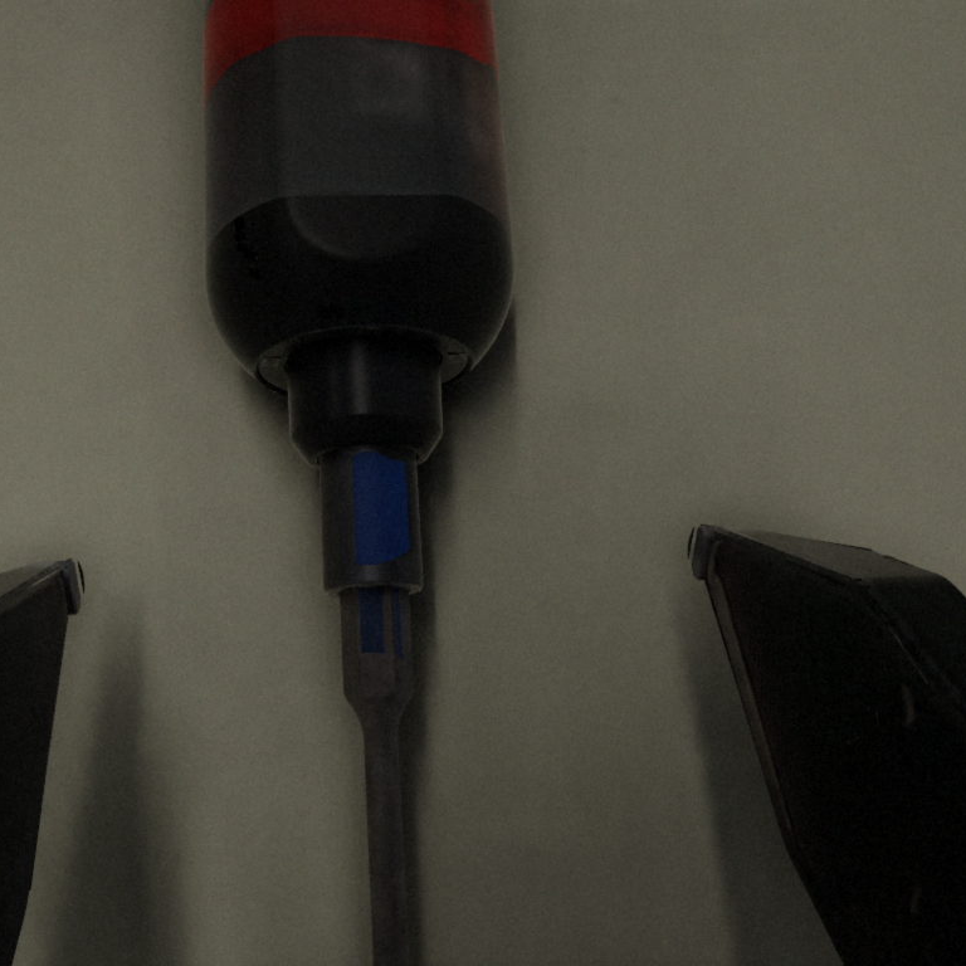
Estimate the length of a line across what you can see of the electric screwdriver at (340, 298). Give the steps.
Real size ≈ 3.2 cm
Edges: (207, 299), (511, 297)
Size in the image = sqrt((511 - 207)^2 + (299 - 297)^2) = 304 px
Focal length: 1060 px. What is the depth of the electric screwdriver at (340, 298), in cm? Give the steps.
Distance = focal length * real size / size in the image = 1060 * 3.2 / 304 = 11.2 cm
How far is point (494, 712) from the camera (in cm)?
12.3
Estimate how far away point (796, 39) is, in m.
0.147
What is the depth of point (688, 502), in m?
0.130
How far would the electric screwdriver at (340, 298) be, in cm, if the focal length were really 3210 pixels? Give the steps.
Distance = focal length * real size / size in the image = 3210 * 3.2 / 304 = 33.8 cm
